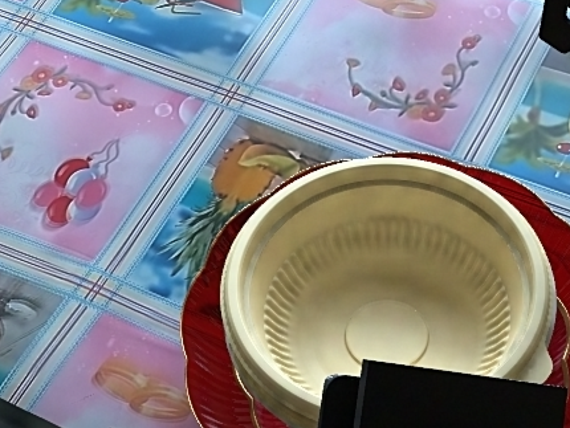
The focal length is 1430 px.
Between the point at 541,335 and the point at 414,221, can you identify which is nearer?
the point at 541,335

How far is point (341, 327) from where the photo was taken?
69.9cm

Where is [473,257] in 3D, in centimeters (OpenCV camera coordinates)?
(9.2, 2.1, 70.0)

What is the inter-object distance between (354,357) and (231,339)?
0.07 metres

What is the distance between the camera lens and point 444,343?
2.262 ft

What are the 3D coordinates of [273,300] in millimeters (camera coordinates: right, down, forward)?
(-5, 41, 693)

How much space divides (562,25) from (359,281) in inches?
6.79

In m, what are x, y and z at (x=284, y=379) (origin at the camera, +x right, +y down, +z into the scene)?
(0.000, 0.072, 0.627)

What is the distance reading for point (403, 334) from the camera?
2.272ft

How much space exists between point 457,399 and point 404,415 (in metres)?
0.02

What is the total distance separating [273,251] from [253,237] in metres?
0.02

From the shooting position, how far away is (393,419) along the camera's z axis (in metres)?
0.43

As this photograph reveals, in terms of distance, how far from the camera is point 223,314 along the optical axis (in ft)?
2.15

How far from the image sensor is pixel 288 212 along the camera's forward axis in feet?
2.28

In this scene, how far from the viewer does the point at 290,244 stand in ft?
2.30

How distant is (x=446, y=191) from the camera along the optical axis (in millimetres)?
697

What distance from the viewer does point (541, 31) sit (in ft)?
2.05

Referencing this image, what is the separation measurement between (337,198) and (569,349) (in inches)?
5.33

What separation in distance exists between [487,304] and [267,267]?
10.8cm
